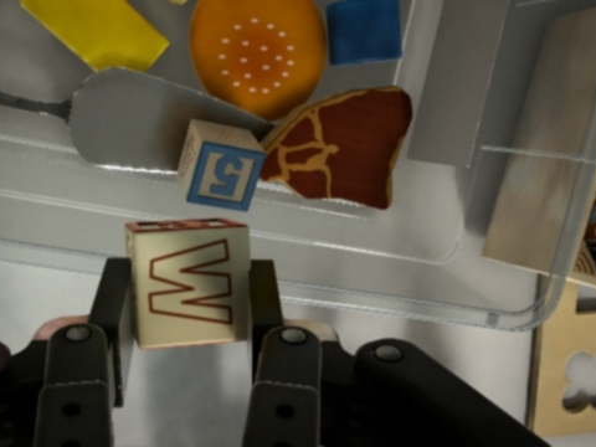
How much further along its pointing direction must the tool tip go to reach the level of the toy steak?
(1) 4.3cm (2) 9.9cm (3) 6.5cm (4) 14.9cm
-> 4
how much do i slide the jaws over and up or down so they're lined up on the cake server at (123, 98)
(1) right: 3.3cm, down: 2.2cm (2) right: 3.3cm, up: 2.2cm (3) left: 3.3cm, up: 2.2cm (4) left: 3.3cm, down: 2.2cm
-> 3
To get my fingers lined up with the toy steak, which way and how far do I move sideways?
(1) right: 5.8cm (2) left: 5.8cm
-> 1
Right or left: which way to slide the gripper toward the blue block at (375, 30)?
(1) left (2) right
-> 2
Along the gripper's pointing direction, how far is the fingertip plane from the blue block at (375, 30)?
(1) 16.0cm (2) 8.8cm (3) 4.8cm
-> 1
From the fingertips, how far forward (along the gripper axis) is the cake server?
(1) 6.4cm (2) 14.2cm
-> 2
